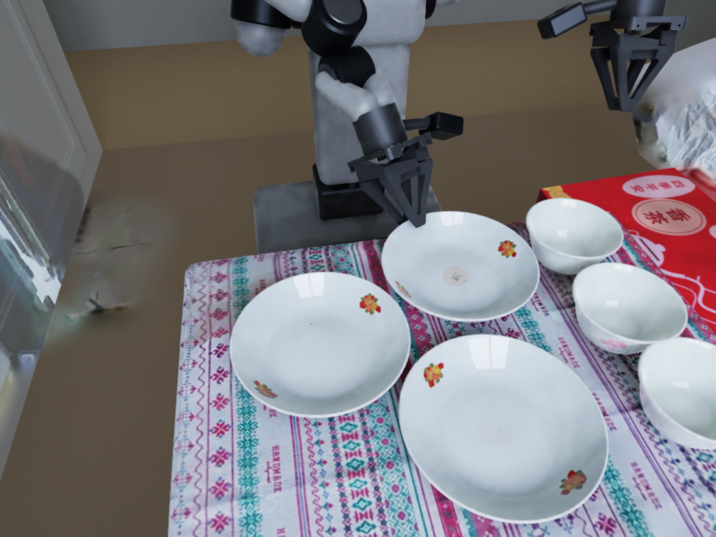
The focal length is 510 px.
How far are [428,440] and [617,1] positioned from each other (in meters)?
0.530

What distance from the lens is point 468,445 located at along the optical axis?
0.456m

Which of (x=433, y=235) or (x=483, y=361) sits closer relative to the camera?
(x=483, y=361)

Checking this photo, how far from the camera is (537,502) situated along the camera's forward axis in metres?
0.412

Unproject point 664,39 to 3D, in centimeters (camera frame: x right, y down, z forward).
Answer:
(34.4, -25.7, 57.5)

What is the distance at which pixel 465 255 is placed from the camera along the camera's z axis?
631 millimetres

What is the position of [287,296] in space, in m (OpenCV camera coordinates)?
(-0.077, 0.031, 0.563)

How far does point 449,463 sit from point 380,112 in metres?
0.375

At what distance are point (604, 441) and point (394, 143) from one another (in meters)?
0.368

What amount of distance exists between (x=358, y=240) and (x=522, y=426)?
2.471 ft

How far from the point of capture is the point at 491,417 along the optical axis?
1.554ft

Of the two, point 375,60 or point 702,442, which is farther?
point 375,60

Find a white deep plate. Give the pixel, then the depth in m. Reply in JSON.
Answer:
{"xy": [434, 259], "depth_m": 0.626}

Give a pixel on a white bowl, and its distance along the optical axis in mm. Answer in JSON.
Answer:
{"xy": [560, 226], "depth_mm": 643}

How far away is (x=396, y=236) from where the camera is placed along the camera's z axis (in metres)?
0.621

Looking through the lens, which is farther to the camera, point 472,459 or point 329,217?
point 329,217

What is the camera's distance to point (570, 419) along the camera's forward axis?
1.526 ft

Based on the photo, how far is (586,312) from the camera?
559 millimetres

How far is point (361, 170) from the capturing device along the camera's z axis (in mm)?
621
